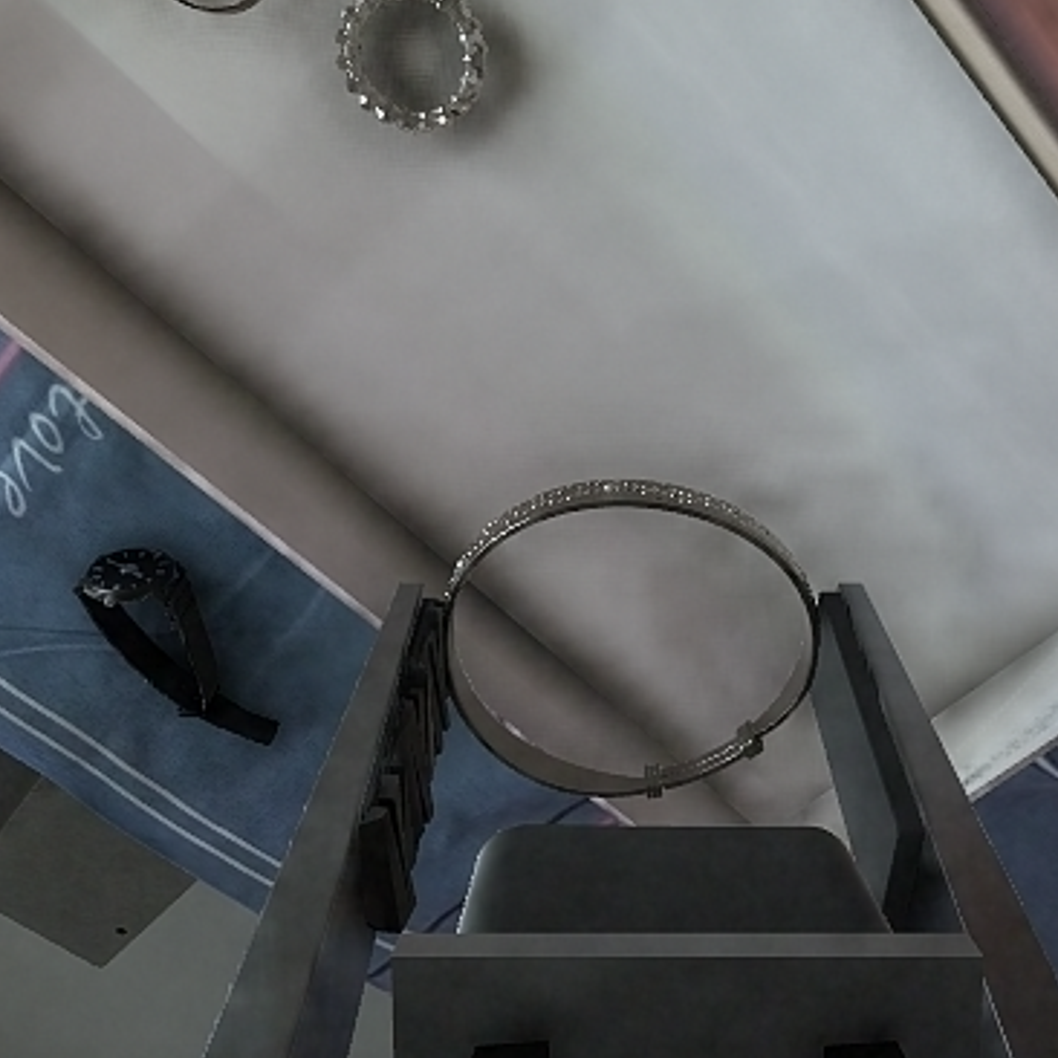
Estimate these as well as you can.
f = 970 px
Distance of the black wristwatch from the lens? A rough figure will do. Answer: roughly 42 cm
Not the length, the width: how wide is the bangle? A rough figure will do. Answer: roughly 6 cm
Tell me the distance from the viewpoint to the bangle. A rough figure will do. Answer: roughly 16 cm
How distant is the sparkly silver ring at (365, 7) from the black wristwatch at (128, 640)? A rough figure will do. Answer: roughly 35 cm
